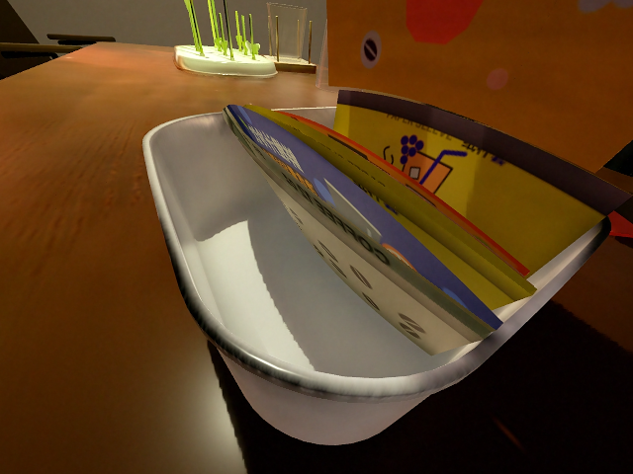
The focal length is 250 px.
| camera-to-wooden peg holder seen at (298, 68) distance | 60.8 centimetres |
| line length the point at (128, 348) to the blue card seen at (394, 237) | 9.0 centimetres |
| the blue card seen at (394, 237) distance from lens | 5.0 centimetres |
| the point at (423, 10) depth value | 7.2 centimetres |
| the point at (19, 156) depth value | 17.9 centimetres |
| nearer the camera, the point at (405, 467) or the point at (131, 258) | The point at (405, 467) |
